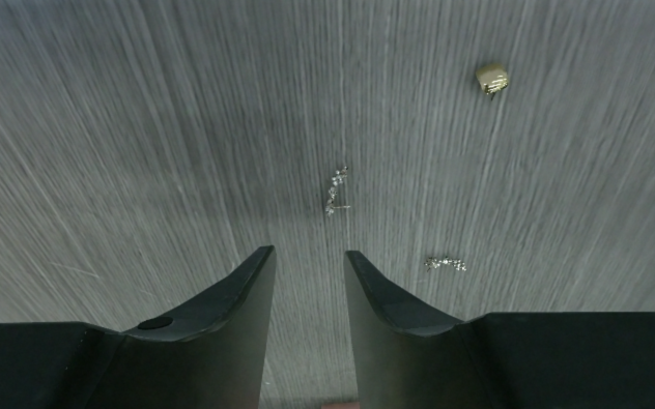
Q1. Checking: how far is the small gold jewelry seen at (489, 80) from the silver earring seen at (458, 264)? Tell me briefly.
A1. Somewhere around 4.2 inches.

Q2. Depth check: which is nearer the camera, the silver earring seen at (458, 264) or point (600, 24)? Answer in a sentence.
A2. Point (600, 24) is in front.

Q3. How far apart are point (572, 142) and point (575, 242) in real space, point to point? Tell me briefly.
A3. Estimated: 2.6 inches.

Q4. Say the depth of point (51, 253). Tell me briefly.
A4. 8.0 inches or so.

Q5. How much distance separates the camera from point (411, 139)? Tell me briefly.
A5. Roughly 6.3 inches.

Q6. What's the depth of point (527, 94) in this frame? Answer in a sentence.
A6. It's roughly 5.8 inches from the lens.

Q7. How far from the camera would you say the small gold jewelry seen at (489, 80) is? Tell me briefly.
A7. Close to 5.4 inches.

